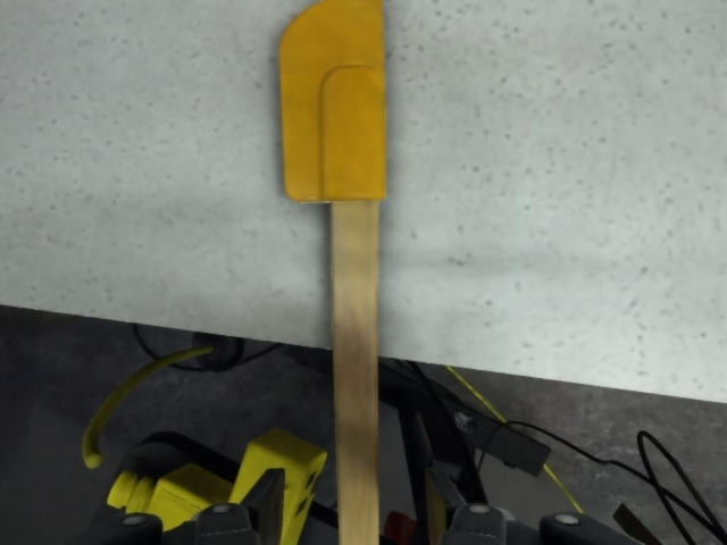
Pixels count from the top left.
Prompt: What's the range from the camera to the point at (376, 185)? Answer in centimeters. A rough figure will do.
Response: 15 centimeters

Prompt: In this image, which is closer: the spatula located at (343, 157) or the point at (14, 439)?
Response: the spatula located at (343, 157)

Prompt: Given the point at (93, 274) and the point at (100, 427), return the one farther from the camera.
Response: the point at (100, 427)

